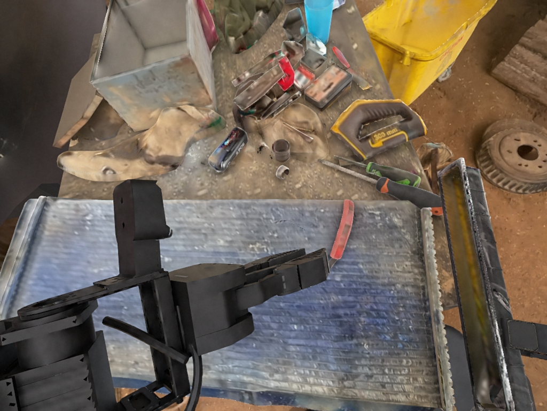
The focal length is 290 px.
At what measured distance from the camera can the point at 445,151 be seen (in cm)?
109.9

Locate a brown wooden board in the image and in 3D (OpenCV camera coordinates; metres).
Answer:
(80, 105), at (-0.439, -0.228, 0.666)

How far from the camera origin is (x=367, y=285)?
17.92 inches

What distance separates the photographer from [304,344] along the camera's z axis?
43.5 centimetres

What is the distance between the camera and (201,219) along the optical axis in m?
0.528

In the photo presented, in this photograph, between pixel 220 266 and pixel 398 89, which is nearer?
pixel 220 266

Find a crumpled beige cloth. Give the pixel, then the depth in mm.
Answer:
[132,164], 638 mm

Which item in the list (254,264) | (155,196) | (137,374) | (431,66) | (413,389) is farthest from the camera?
(431,66)

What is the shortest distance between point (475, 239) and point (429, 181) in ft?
2.853

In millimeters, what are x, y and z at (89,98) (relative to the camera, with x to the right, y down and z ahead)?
(-396, -230, 629)

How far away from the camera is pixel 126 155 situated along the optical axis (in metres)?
0.643

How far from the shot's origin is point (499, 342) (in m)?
0.286

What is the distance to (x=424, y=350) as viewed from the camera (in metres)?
0.416

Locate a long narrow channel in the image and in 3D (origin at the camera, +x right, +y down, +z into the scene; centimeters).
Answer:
(467, 197), at (22.8, -1.0, 34.4)

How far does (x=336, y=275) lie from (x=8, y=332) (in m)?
0.393

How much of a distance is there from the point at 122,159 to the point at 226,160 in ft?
0.787

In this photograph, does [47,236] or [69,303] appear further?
[47,236]

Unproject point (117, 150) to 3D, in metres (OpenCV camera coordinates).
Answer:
(-0.352, -0.125, 0.661)

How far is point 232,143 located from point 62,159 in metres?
0.404

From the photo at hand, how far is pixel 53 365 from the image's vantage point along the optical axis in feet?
0.573
